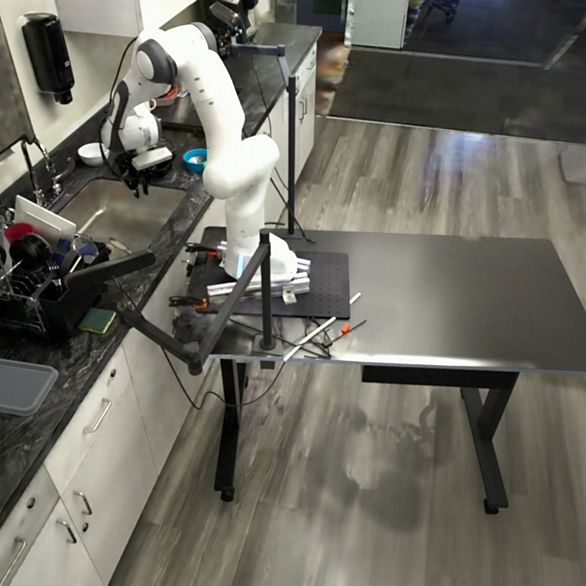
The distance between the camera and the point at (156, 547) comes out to 2.03 m.
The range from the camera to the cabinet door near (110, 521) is 1.76 m.
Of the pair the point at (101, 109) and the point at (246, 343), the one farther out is the point at (101, 109).
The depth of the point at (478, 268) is 1.87 m.
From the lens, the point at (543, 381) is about 2.61 m away.
